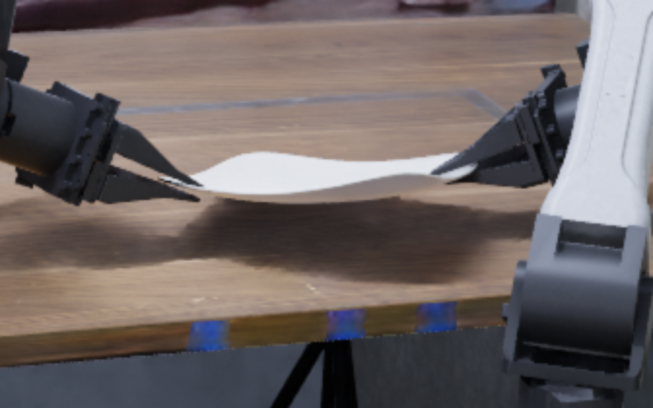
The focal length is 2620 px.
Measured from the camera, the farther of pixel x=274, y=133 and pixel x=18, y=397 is pixel x=18, y=397.
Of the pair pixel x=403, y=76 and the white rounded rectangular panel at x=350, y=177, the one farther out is pixel x=403, y=76.
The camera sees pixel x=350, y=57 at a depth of 2.44m.
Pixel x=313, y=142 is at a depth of 2.18m.
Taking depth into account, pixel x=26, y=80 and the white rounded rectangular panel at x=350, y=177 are 0.42m apart.
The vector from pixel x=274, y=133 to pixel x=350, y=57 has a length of 0.26m.
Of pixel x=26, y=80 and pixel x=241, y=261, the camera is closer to pixel x=241, y=261.
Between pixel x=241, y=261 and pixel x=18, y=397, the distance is 1.46m.
